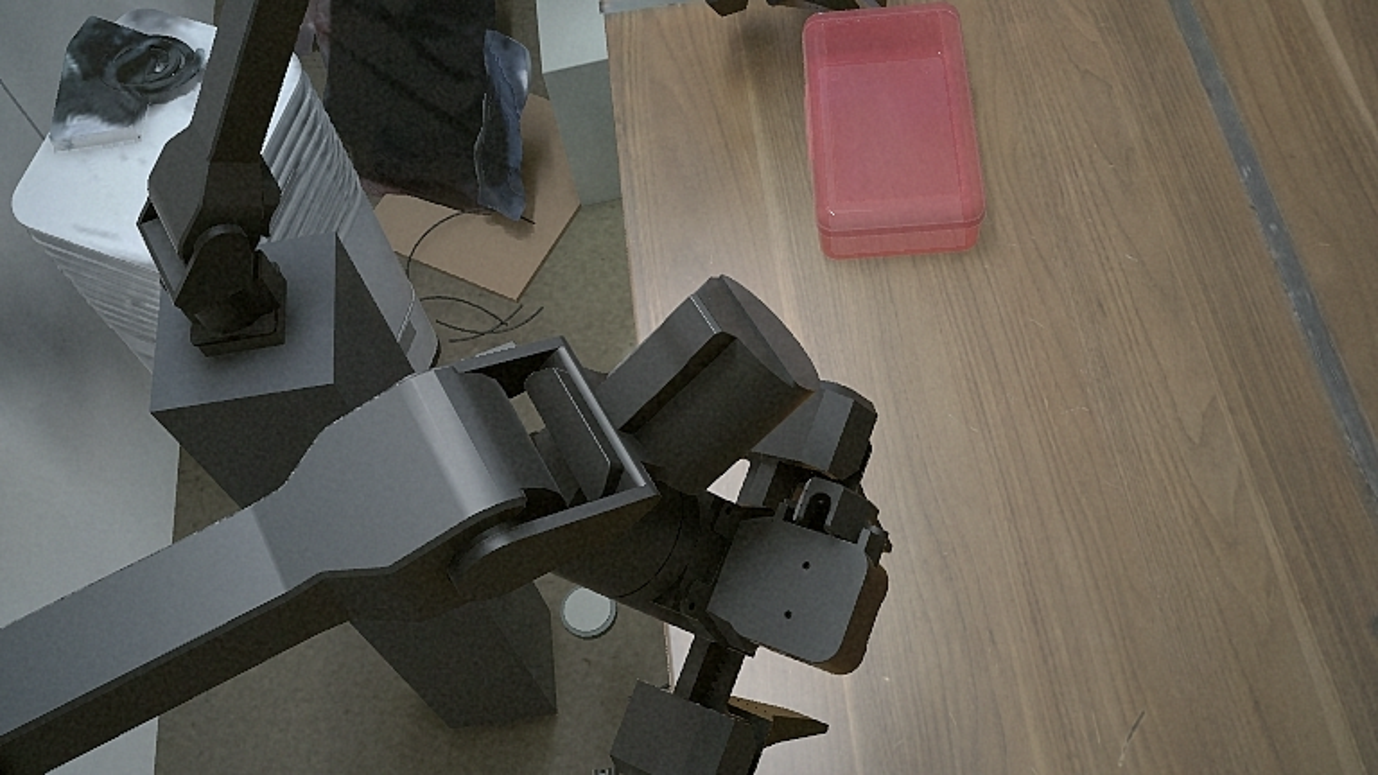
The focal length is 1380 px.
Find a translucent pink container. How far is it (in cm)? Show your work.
Position in the image: (878, 67)
Endpoints: (805, 139), (975, 124)
Size in pixels = √((975 − 805)² + (139 − 124)²) = 171 px
True size ≈ 12.3 cm
Distance = focal length × true size ÷ size in pixels = 1380 × 12.3 ÷ 171 = 99.3 cm
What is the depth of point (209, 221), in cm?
91.7
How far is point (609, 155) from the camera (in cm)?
207.4
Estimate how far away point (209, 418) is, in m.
1.04
